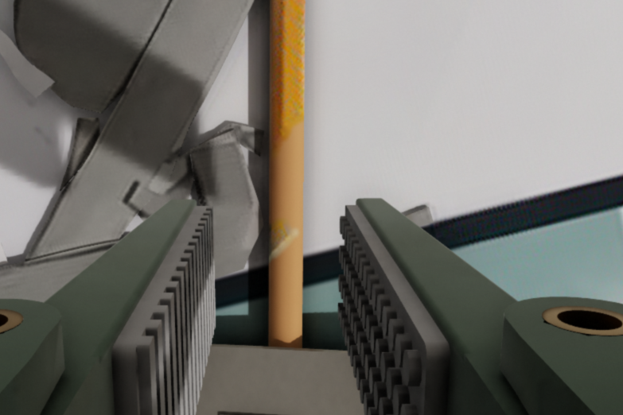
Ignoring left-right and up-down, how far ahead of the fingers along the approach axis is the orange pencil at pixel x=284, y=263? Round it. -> 3 cm
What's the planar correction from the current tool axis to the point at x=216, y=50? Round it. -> Left 1 cm, up 4 cm
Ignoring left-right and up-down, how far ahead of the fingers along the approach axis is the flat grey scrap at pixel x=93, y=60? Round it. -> 5 cm
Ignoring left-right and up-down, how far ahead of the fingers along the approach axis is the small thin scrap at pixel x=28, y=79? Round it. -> 5 cm
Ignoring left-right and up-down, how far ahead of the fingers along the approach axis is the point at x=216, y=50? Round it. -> 5 cm
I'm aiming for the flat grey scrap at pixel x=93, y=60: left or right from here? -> Left
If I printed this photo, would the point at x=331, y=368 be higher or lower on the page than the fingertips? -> Lower
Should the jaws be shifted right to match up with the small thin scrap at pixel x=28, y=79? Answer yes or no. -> No
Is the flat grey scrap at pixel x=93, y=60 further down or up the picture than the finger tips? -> Up
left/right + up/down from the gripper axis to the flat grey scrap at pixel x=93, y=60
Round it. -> Left 4 cm, up 4 cm
